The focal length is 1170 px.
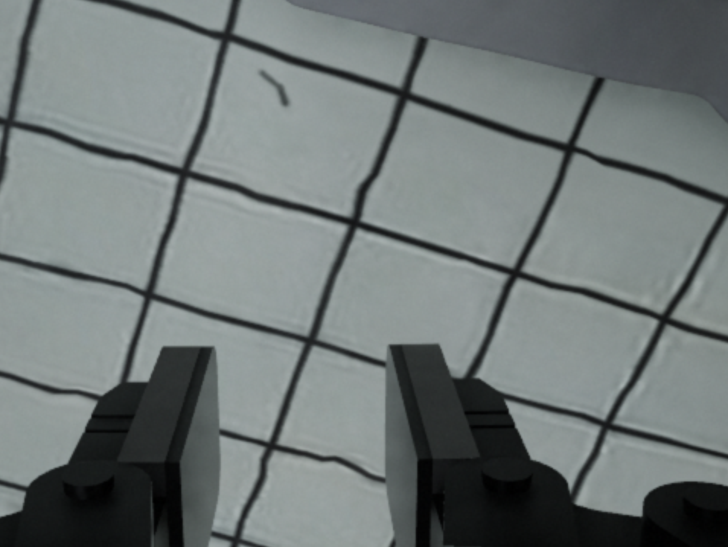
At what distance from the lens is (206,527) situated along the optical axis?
14.4cm

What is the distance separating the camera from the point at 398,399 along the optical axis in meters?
0.142

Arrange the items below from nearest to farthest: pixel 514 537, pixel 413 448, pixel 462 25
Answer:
pixel 514 537 < pixel 413 448 < pixel 462 25

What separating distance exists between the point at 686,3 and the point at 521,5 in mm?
36

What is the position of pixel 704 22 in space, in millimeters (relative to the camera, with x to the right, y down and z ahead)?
(74, -55, 259)

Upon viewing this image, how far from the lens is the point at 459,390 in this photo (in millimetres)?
149

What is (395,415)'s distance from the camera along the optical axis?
0.146 metres

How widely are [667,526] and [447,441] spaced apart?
0.089ft

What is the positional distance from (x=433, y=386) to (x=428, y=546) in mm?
22

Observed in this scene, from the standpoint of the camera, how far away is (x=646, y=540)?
0.359 ft

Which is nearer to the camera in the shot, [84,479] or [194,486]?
[84,479]

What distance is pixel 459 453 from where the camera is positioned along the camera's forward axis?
0.123m

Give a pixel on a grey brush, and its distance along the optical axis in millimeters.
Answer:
(492, 9), 251 millimeters

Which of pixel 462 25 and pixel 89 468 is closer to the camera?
pixel 89 468

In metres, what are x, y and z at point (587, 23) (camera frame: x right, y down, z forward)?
(0.048, -0.054, 0.254)

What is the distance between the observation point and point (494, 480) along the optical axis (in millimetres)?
113

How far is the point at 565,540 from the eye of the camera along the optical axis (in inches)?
4.12

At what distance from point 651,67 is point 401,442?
0.150 m
